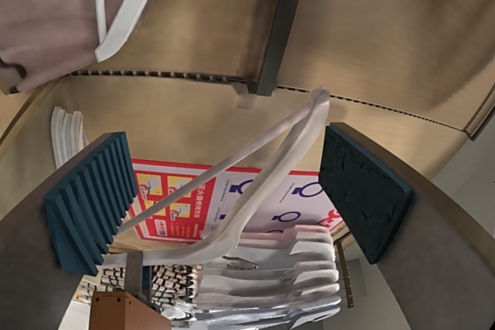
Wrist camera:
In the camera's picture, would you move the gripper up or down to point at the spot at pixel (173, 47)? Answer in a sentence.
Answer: To face the spot at pixel (173, 47) head-on, the arm should shift in its camera frame up.
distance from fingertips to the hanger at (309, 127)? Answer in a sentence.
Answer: The separation between the fingertips and the hanger at (309, 127) measures 5.7 inches.
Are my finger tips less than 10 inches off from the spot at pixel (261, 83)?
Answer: no
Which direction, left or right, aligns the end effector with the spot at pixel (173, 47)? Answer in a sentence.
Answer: Measured against the claw, the spot at pixel (173, 47) lies left.
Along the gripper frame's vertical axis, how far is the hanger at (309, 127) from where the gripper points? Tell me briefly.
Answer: The gripper should go 1.0 inches down.
